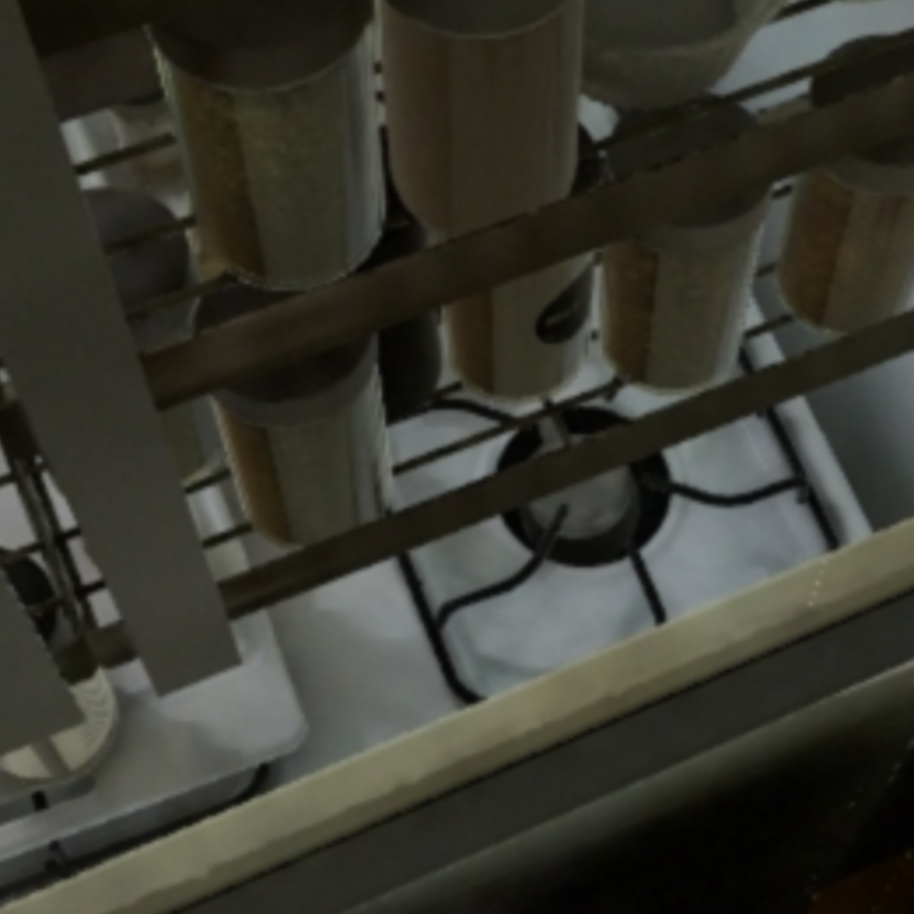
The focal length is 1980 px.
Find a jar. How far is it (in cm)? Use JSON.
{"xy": [488, 159], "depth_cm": 42.4}
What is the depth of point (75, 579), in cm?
55.6
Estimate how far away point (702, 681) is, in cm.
76.5
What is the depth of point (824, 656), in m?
0.807
